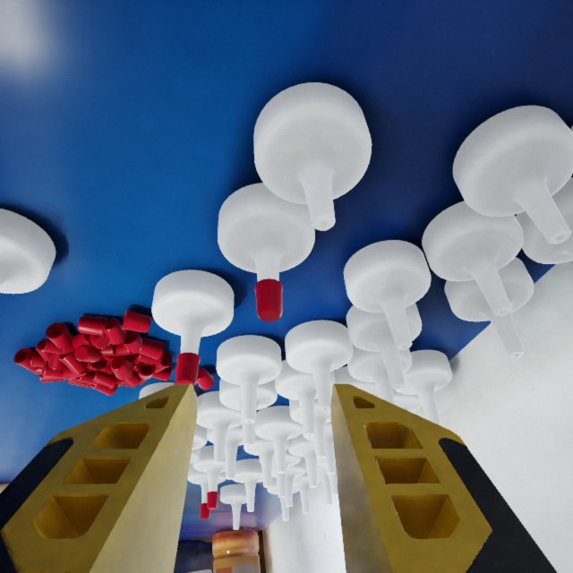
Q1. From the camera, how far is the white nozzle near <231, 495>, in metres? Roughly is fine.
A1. About 0.40 metres.

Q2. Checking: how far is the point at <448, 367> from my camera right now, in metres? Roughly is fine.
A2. 0.22 metres or so.

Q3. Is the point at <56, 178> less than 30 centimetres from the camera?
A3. Yep.

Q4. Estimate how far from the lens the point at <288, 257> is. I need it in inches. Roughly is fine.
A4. Looks like 6 inches.

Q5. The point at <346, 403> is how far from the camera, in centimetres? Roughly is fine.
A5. About 11 centimetres from the camera.

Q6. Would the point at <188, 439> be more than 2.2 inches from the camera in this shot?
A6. Yep.

